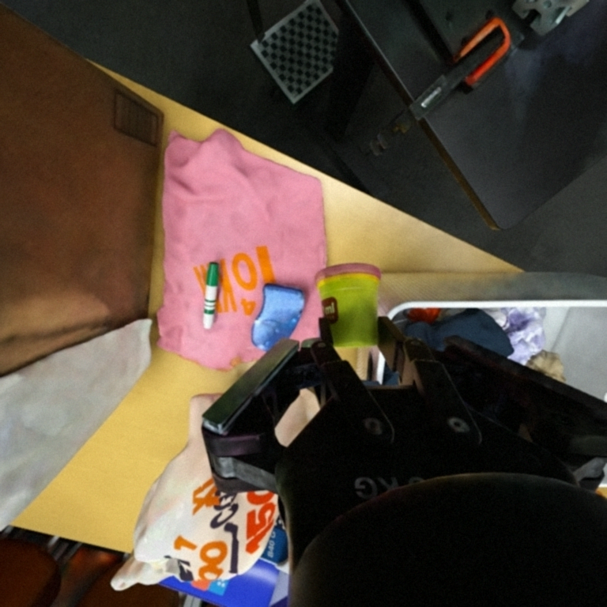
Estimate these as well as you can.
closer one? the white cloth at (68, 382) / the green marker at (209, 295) The white cloth.
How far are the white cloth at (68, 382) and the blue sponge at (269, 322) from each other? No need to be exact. About 26 centimeters.
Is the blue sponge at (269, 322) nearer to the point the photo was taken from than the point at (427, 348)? No.
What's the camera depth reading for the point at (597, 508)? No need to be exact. About 3 centimeters.
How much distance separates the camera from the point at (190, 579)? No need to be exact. About 28 centimeters.
